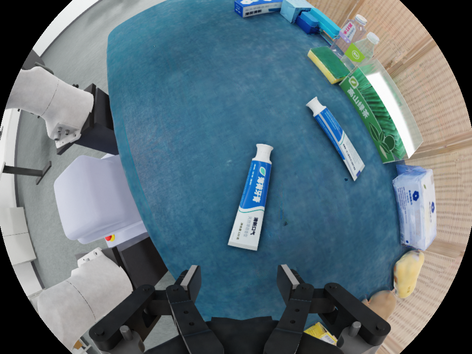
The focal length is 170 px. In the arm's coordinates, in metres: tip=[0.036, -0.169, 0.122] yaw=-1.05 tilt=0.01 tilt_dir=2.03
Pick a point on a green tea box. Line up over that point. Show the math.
Green tea box: at (362, 80)
Going straight down, the gripper lands at: (238, 229)
Gap right in the image ≈ 0.284 m
Gap up in the image ≈ 0.311 m
Image right, in the arm's axes = (cos(yaw), sin(yaw)) = (cos(-1.05), sin(-1.05)) = (0.498, -0.867)
Image up, in the arm's axes = (-sin(yaw), cos(yaw)) = (0.867, 0.498)
Move = gap right * image right + gap up * image up = 0.284 * (0.498, -0.867) + 0.311 * (0.867, 0.498) = (0.411, -0.091) m
New position = tip + move = (0.036, -0.169) + (0.411, -0.091) = (0.447, -0.260) m
Length of the move = sqrt(0.411^2 + (-0.091)^2) = 0.421 m
Already lined up (within 0.02 m)? 0.421 >= 0.02, so no
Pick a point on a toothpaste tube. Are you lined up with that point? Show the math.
Toothpaste tube: at (255, 191)
Going straight down, the gripper lands at: (238, 229)
Gap right in the image ≈ 0.029 m
Gap up in the image ≈ 0.072 m
Image right, in the arm's axes = (cos(yaw), sin(yaw)) = (cos(-1.05), sin(-1.05)) = (0.498, -0.867)
Image up, in the arm's axes = (-sin(yaw), cos(yaw)) = (0.867, 0.498)
Move = gap right * image right + gap up * image up = 0.029 * (0.498, -0.867) + 0.072 * (0.867, 0.498) = (0.077, 0.011) m
New position = tip + move = (0.036, -0.169) + (0.077, 0.011) = (0.113, -0.158) m
Length of the move = sqrt(0.077^2 + 0.011^2) = 0.078 m
Lined up (within 0.02 m)? 0.078 >= 0.02, so no
